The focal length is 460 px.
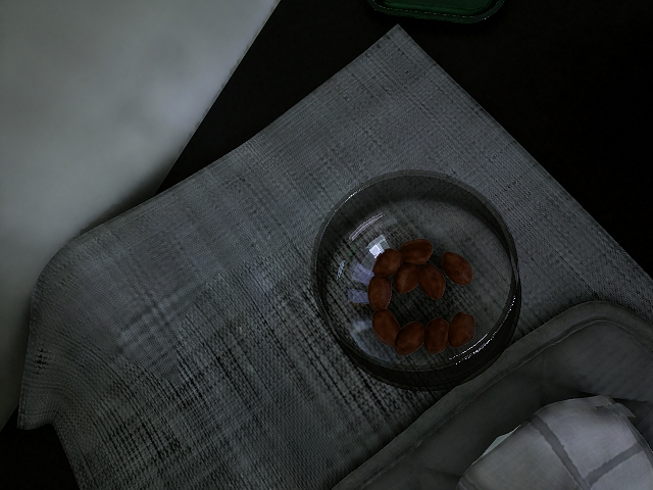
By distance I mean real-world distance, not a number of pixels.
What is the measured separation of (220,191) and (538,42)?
0.22 m

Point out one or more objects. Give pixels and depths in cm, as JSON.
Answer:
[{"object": "clear glass cup", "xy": [441, 224], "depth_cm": 24.5}, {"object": "almond", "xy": [380, 320], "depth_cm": 25.0}]

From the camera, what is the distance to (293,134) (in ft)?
0.99

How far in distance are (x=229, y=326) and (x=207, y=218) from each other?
0.07 metres

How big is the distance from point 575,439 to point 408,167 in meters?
0.16

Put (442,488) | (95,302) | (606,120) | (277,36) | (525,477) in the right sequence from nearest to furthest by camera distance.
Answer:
1. (525,477)
2. (442,488)
3. (606,120)
4. (95,302)
5. (277,36)

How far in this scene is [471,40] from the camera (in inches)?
11.44

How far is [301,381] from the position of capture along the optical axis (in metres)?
0.27

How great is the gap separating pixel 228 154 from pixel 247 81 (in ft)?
0.19

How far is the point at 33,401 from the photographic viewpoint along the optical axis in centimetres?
27.7

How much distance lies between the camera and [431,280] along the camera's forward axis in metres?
0.25

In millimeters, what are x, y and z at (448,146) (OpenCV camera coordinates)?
(73, -59, 277)

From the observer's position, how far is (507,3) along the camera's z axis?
291 mm

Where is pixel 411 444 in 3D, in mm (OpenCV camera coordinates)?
(44, 103, 240)

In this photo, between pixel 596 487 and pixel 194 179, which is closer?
pixel 596 487

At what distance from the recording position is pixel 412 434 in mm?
239

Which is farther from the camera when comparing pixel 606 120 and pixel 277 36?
pixel 277 36

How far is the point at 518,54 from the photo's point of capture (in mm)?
282
